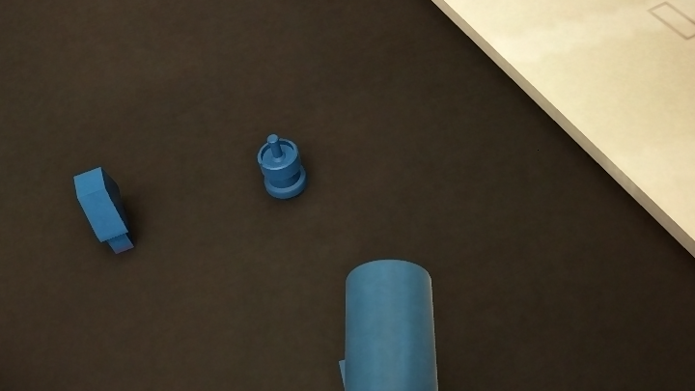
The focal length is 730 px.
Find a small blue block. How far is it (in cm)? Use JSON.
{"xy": [101, 186], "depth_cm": 22.9}
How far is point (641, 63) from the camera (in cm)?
25.0
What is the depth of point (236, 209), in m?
0.250
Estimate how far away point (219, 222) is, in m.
0.248
